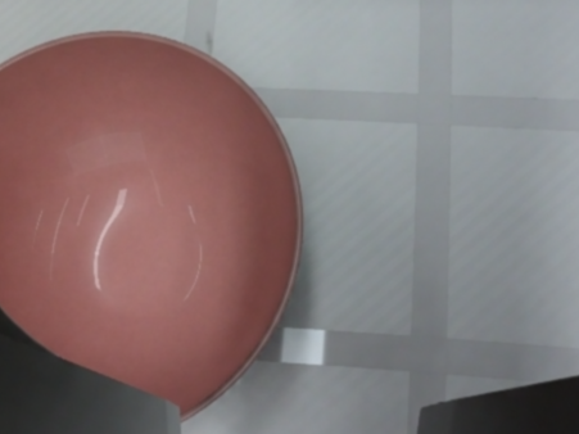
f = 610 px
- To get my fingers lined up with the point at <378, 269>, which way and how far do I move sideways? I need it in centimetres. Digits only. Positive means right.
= 3.6
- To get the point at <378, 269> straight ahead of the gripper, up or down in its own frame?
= down
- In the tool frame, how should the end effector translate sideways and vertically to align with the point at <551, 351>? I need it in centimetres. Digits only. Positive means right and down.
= 9.0, 4.1
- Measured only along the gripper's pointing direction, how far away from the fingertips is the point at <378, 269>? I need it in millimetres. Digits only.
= 106
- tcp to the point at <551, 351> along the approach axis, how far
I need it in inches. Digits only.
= 3.3
